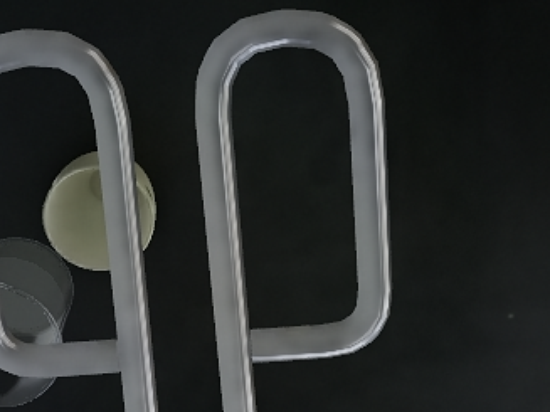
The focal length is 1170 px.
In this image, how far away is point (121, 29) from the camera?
460 mm

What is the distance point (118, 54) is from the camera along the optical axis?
1.520 ft

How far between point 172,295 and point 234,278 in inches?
12.03

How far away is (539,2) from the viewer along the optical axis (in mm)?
463

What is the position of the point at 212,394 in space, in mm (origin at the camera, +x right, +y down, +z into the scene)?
(-28, 84, 514)

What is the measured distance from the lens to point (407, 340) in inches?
20.04

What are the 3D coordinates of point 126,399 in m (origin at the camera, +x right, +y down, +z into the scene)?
(-0.026, 0.034, 0.202)

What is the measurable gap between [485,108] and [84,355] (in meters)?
0.308

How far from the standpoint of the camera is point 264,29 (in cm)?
18.4

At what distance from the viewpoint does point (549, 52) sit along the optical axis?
470mm

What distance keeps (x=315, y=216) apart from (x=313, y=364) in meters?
0.069

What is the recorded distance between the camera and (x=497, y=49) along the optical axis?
0.469 metres

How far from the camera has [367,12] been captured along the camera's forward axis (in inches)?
18.18

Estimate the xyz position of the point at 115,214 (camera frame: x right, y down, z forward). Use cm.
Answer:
(-2.6, 0.1, 19.2)

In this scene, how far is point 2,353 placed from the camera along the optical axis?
0.648 ft
